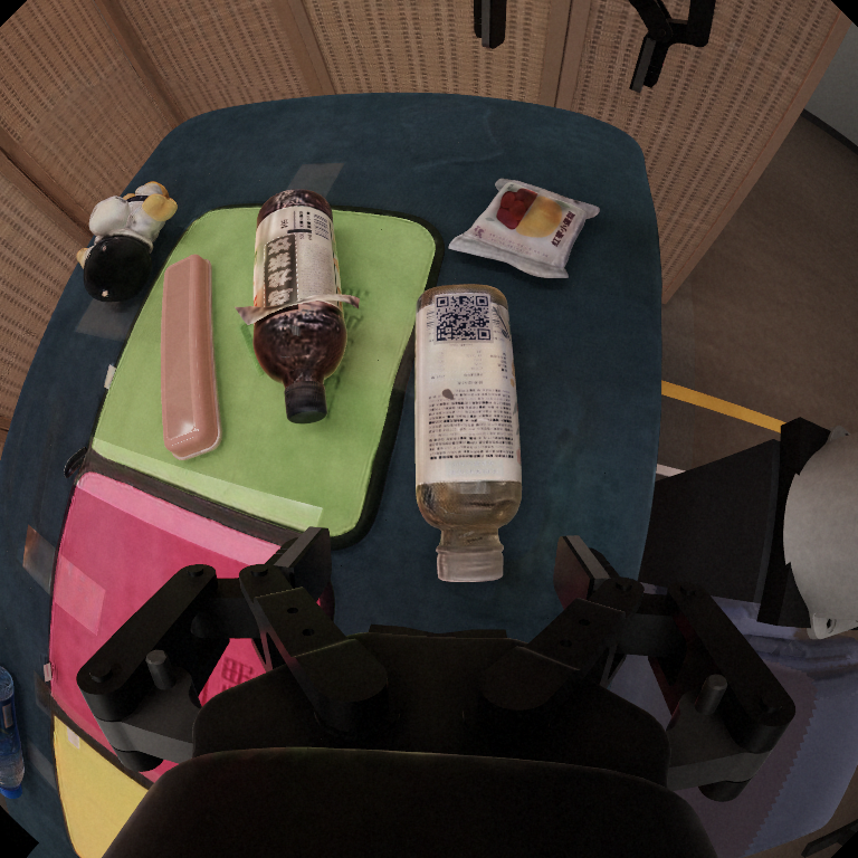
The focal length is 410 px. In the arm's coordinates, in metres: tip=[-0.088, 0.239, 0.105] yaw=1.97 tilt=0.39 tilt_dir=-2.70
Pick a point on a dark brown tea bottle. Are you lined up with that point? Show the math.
Dark brown tea bottle: pixel (283, 334)
Where the gripper would land: (447, 546)
Offset right in the picture ≈ -0.105 m
Offset up in the picture ≈ 0.120 m
Picture right, in the arm's axes = (cos(yaw), sin(yaw)) = (cos(1.97), sin(1.97)) = (-0.389, 0.921)
Picture up, in the arm's axes = (-sin(yaw), cos(yaw)) = (-0.921, -0.389)
Move = offset right × picture right + offset up × picture up = -0.105 × (-0.389, 0.921) + 0.120 × (-0.921, -0.389) = (-0.070, -0.143) m
Target = tip + move = (-0.088, 0.239) + (-0.070, -0.143) = (-0.158, 0.096) m
Distance to move = √((-0.070)² + (-0.143)²) = 0.159 m
Lined up (within 0.02 m)? 0.159 ≥ 0.02, so no
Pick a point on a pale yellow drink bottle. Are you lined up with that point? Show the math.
Pale yellow drink bottle: pixel (466, 413)
Where the gripper would land: (447, 546)
Offset right in the picture ≈ 0.008 m
Offset up in the picture ≈ 0.071 m
Picture right, in the arm's axes = (cos(yaw), sin(yaw)) = (cos(1.97), sin(1.97)) = (-0.389, 0.921)
Picture up, in the arm's axes = (-sin(yaw), cos(yaw)) = (-0.921, -0.389)
Move = offset right × picture right + offset up × picture up = 0.008 × (-0.389, 0.921) + 0.071 × (-0.921, -0.389) = (-0.069, -0.020) m
Target = tip + move = (-0.088, 0.239) + (-0.069, -0.020) = (-0.157, 0.219) m
Distance to move = √((-0.069)² + (-0.020)²) = 0.072 m
Lined up (within 0.02 m)? 0.072 ≥ 0.02, so no
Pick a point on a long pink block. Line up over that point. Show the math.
Long pink block: pixel (186, 333)
Where the gripper would land: (447, 546)
Offset right in the picture ≈ -0.218 m
Offset up in the picture ≈ 0.149 m
Picture right, in the arm's axes = (cos(yaw), sin(yaw)) = (cos(1.97), sin(1.97)) = (-0.389, 0.921)
Picture up, in the arm's axes = (-sin(yaw), cos(yaw)) = (-0.921, -0.389)
Move = offset right × picture right + offset up × picture up = -0.218 × (-0.389, 0.921) + 0.149 × (-0.921, -0.389) = (-0.052, -0.259) m
Target = tip + move = (-0.088, 0.239) + (-0.052, -0.259) = (-0.140, -0.020) m
Distance to move = √((-0.052)² + (-0.259)²) = 0.264 m
Lined up before the move (within 0.02 m)? 0.264 ≥ 0.02, so no
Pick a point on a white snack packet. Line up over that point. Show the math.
White snack packet: pixel (537, 231)
Where the gripper would land: (447, 546)
Offset right in the picture ≈ 0.067 m
Offset up in the picture ≈ 0.238 m
Picture right, in the arm's axes = (cos(yaw), sin(yaw)) = (cos(1.97), sin(1.97)) = (-0.389, 0.921)
Picture up, in the arm's axes = (-sin(yaw), cos(yaw)) = (-0.921, -0.389)
Move = offset right × picture right + offset up × picture up = 0.067 × (-0.389, 0.921) + 0.238 × (-0.921, -0.389) = (-0.245, -0.031) m
Target = tip + move = (-0.088, 0.239) + (-0.245, -0.031) = (-0.333, 0.208) m
Distance to move = √((-0.245)² + (-0.031)²) = 0.247 m
Lined up before the move (within 0.02 m)? 0.247 ≥ 0.02, so no
